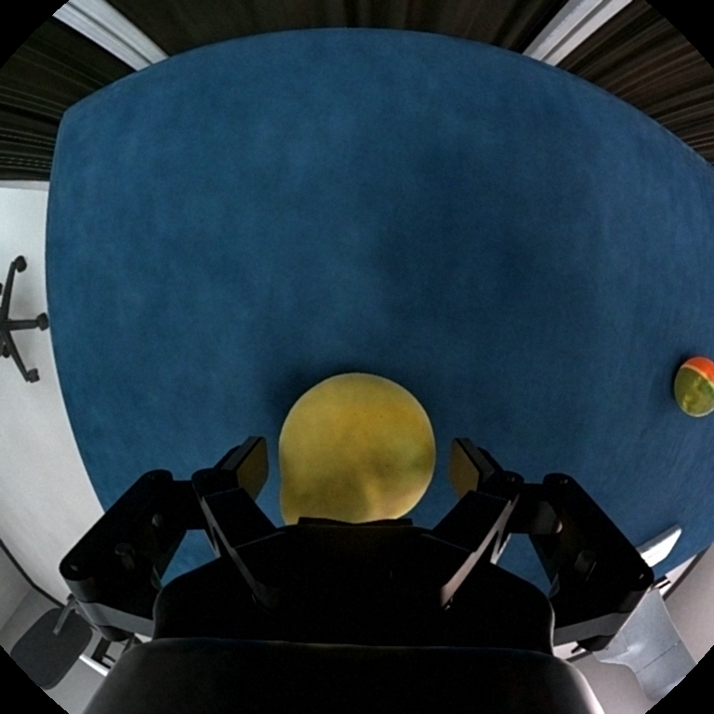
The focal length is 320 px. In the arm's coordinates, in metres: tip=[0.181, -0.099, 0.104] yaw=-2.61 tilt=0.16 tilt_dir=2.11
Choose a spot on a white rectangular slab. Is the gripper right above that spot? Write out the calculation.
White rectangular slab: at (662, 542)
Where the gripper would land: (359, 417)
Offset right in the image ≈ 0.393 m
Offset up in the image ≈ -0.209 m
Image right, in the arm's axes = (cos(yaw), sin(yaw)) = (cos(-2.61), sin(-2.61)) = (-0.862, -0.507)
Image up, in the arm's axes = (-sin(yaw), cos(yaw)) = (0.507, -0.862)
Move = offset right × image right + offset up × image up = 0.393 × (-0.862, -0.507) + (-0.209) × (0.507, -0.862) = (-0.445, -0.019) m
Target = tip + move = (0.181, -0.099) + (-0.445, -0.019) = (-0.264, -0.118) m
Distance to move = √((-0.445)² + (-0.019)²) = 0.445 m
Lined up (within 0.02 m)? 0.445 ≥ 0.02, so no
